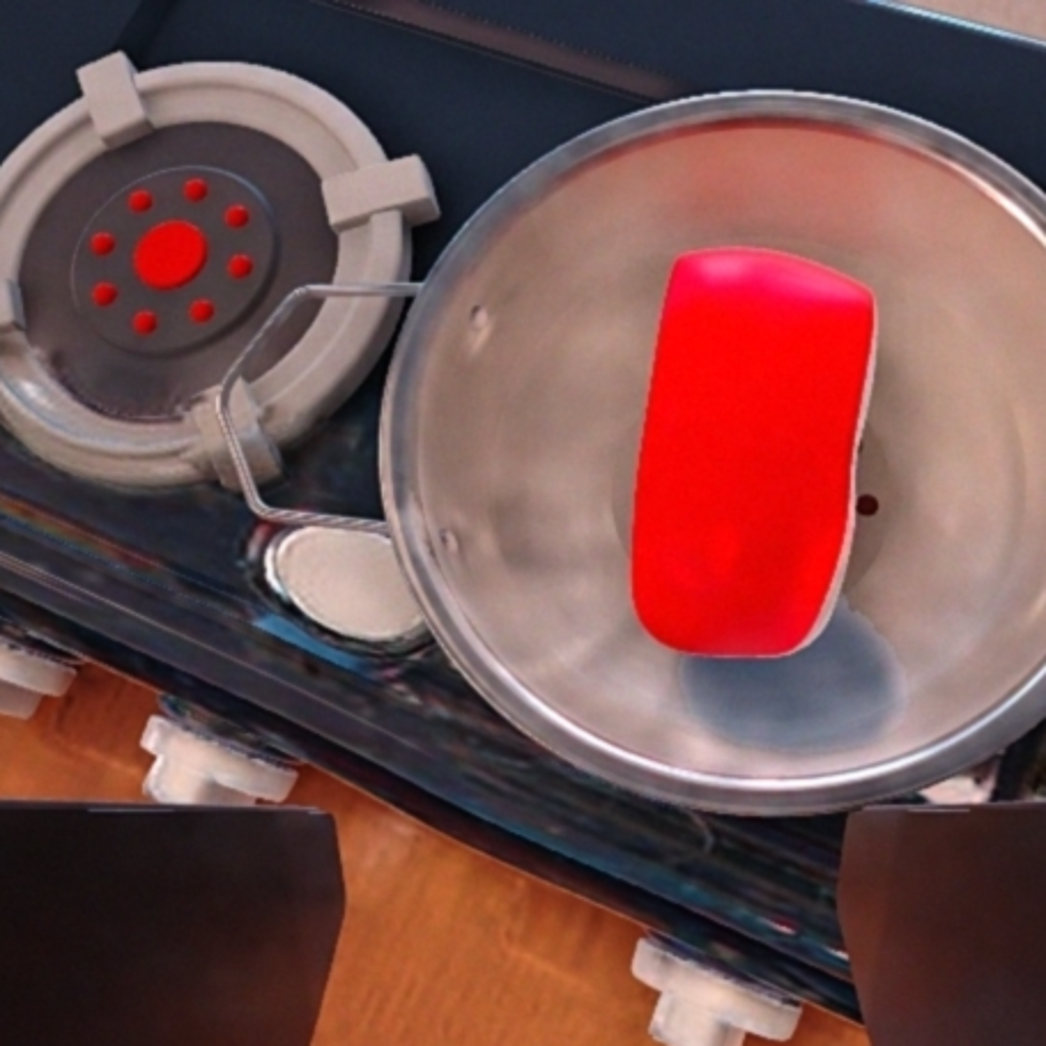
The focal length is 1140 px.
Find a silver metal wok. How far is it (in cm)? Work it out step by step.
Position in the image: (971, 290)
Edges: (612, 121), (965, 769)
Span in pixels = √((965 − 612)² + (769 − 121)²) = 738 px
Real span ≈ 9.9 cm
Distance from the camera = focal length × real span / span in pixels = 1140 × 9.9 / 738 = 15.3 cm
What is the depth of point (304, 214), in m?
0.198
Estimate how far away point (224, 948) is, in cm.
7.4
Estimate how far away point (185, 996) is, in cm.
6.8
